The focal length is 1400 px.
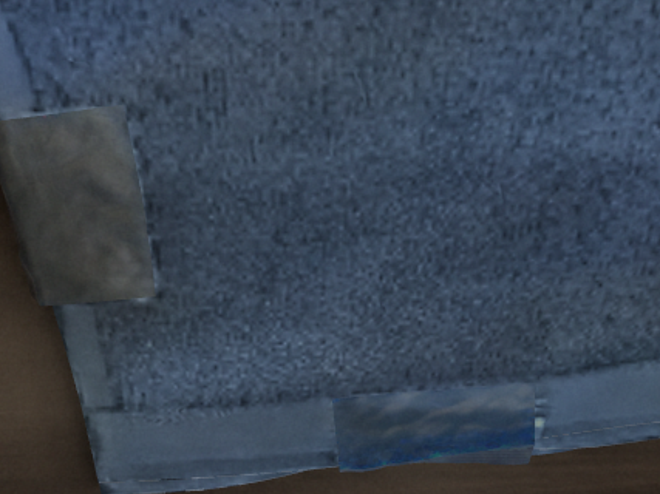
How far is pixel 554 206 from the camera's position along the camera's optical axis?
284 mm

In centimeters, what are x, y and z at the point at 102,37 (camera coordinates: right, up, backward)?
(-4.1, 3.8, -25.2)

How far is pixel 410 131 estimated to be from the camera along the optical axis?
27.0 cm

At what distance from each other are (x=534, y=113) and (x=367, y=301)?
0.055m

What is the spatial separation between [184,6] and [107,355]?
0.284 ft

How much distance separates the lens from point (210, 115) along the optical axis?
0.264 m

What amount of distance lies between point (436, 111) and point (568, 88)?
0.081 feet

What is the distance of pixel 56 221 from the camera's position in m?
0.279

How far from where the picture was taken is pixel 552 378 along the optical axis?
1.036 ft

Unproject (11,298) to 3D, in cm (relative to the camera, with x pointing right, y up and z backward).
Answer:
(-6.9, -1.1, -29.8)

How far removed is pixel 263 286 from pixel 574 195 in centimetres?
6.6

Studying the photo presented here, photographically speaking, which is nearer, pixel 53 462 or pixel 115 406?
pixel 115 406

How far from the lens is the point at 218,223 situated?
0.280m

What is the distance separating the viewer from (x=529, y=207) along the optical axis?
0.932 feet

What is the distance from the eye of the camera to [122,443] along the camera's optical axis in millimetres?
317

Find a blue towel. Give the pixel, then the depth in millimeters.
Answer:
(351, 232), 284 millimeters
